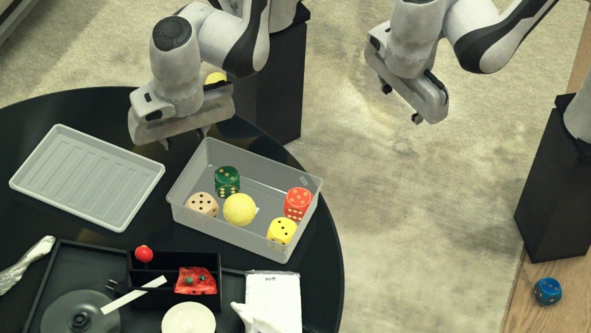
Question: The green die at (228,184) and the point at (446,49): distance?
Answer: 3.7 feet

Question: Depth of the tennis ball at (242,203) from the viewer?
Answer: 6.2 feet

Question: Range to the green die at (228,184)?
Answer: 6.4 feet

Question: Is the distance from the camera to the white stick at (126,298) greater than the distance to the blue die at (544,294)?
Answer: No

Question: I'd like the distance from the camera to the translucent box lid at (104,190).
Answer: 6.5 feet

